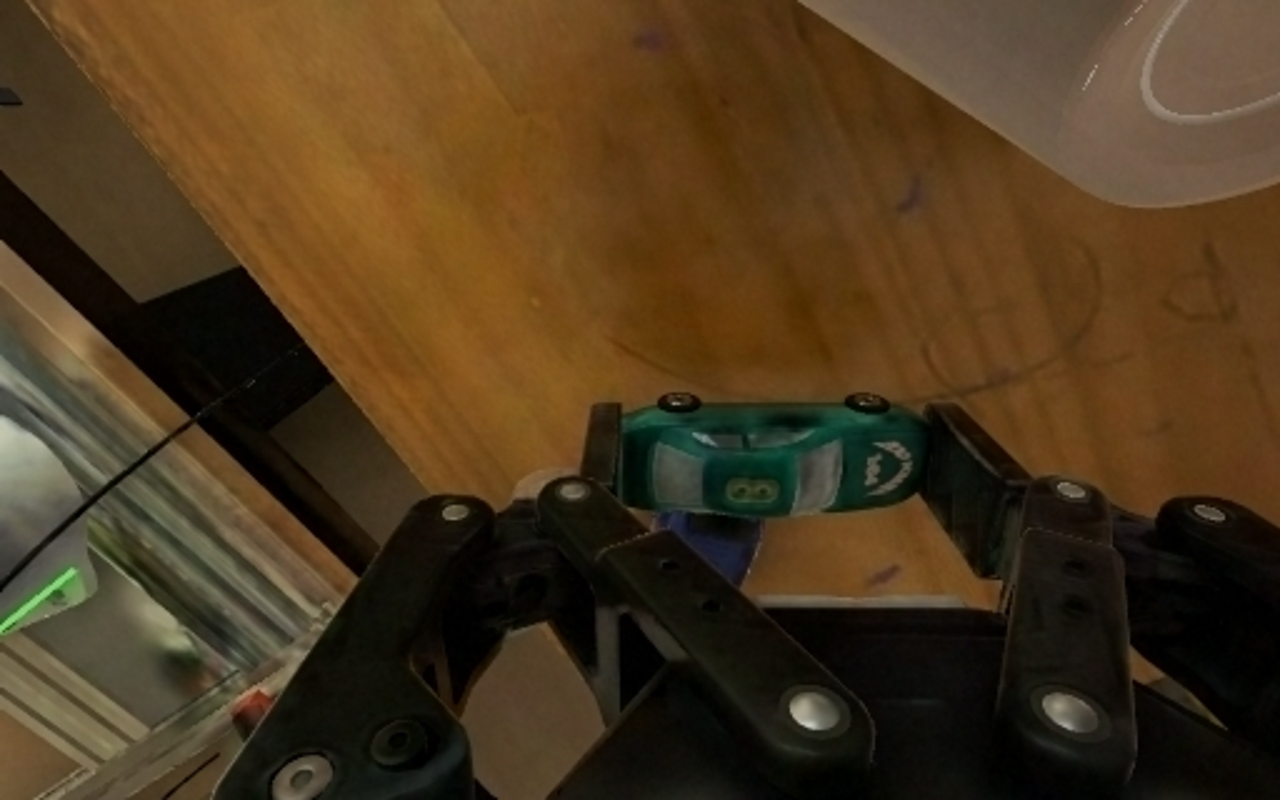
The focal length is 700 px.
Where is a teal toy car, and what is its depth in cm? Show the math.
Position in the image: (783, 446)
Opposite edges: (776, 403), (776, 517)
Apparent span = 517 - 403 = 114 px
True span: about 2.4 cm
Distance from the camera = focal length * true span / apparent span = 700 * 2.4 / 114 = 14.7 cm
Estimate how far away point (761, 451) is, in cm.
14.2
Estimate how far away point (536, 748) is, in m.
1.544
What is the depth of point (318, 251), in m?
0.185
